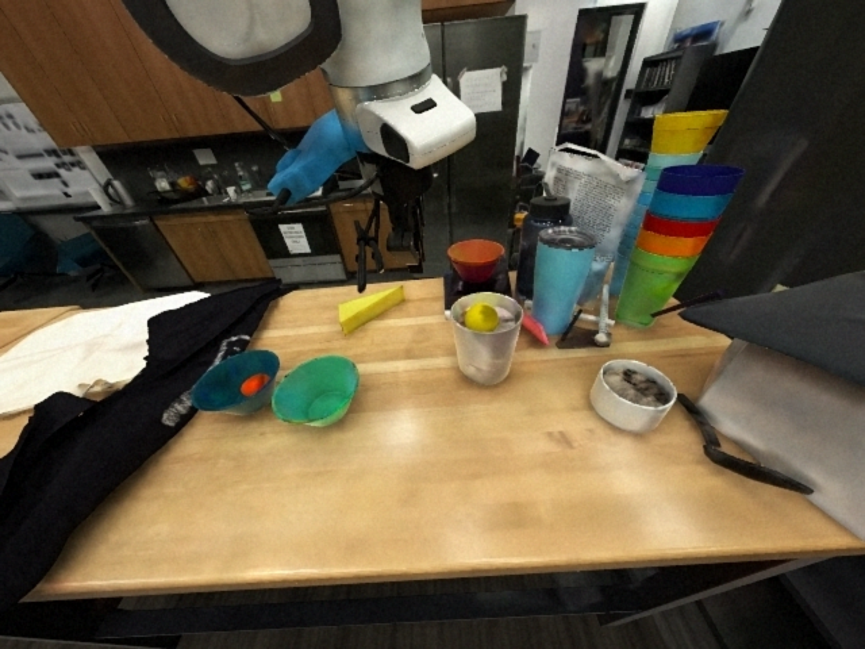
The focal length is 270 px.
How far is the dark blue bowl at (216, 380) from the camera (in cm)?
41.9
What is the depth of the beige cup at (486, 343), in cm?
42.4
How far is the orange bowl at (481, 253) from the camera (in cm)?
57.8
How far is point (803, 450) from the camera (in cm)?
27.6
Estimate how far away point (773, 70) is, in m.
0.539
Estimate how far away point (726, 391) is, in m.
0.326
